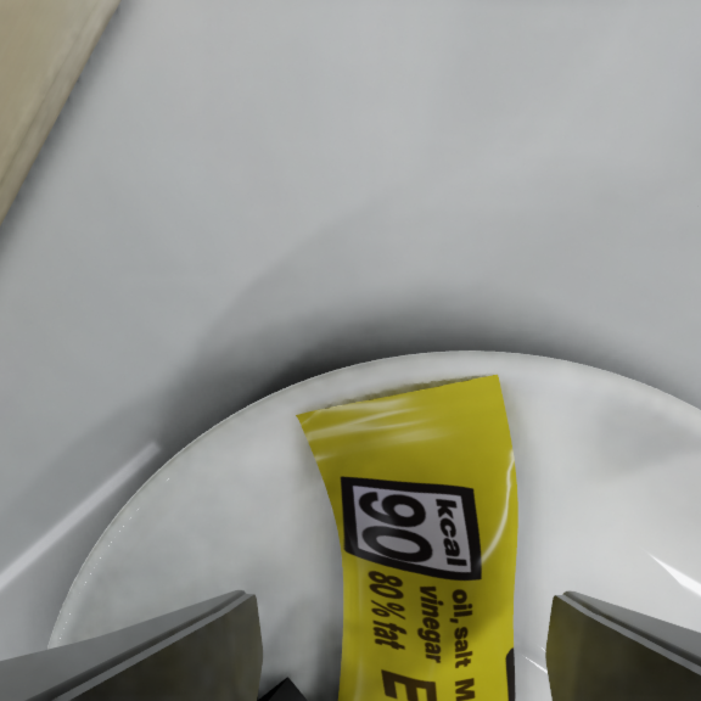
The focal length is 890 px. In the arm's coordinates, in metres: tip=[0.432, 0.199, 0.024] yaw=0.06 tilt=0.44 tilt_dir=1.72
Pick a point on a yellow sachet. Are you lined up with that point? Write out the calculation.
Yellow sachet: at (380, 463)
Going straight down, the gripper lands at: (406, 586)
Gap right in the image: about -0.003 m
Gap up in the image: about 0.017 m
Image right, in the arm's axes = (cos(yaw), sin(yaw)) = (cos(0.06), sin(0.06)) = (0.998, 0.060)
Image up, in the arm's axes = (-sin(yaw), cos(yaw)) = (-0.060, 0.998)
Move = gap right * image right + gap up * image up = -0.003 * (0.998, 0.060) + 0.017 * (-0.060, 0.998) = (-0.004, 0.017) m
Target = tip + move = (0.432, 0.199) + (-0.004, 0.017) = (0.428, 0.216) m
Distance to move = sqrt((-0.004)^2 + 0.017^2) = 0.017 m
Lined up (within 0.02 m)? 0.017 < 0.02, so yes
